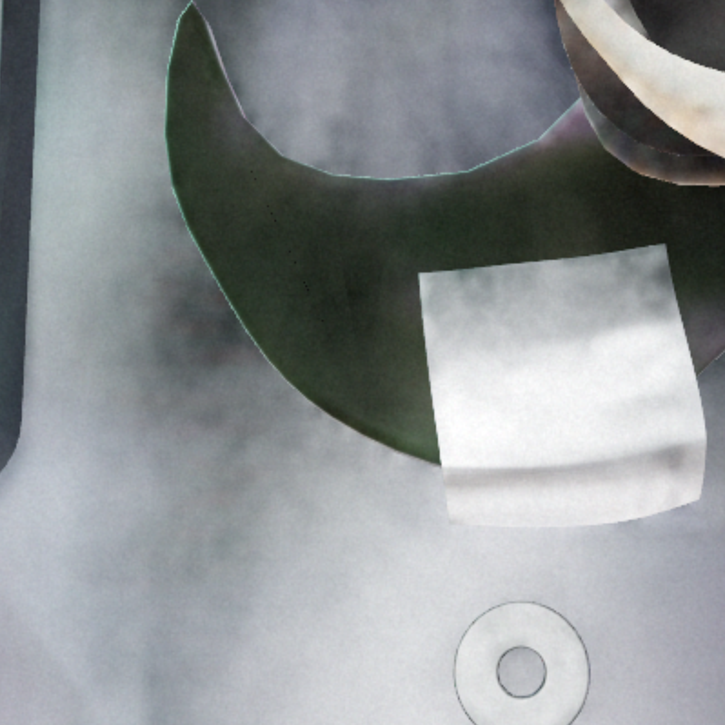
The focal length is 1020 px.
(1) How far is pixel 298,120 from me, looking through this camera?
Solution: approximately 6.8 in
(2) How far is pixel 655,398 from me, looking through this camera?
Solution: approximately 5.7 in
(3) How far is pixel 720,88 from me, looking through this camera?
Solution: approximately 3.1 in
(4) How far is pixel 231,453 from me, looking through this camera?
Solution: approximately 6.3 in
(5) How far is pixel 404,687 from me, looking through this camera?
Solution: approximately 5.8 in
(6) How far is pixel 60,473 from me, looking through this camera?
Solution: approximately 6.4 in
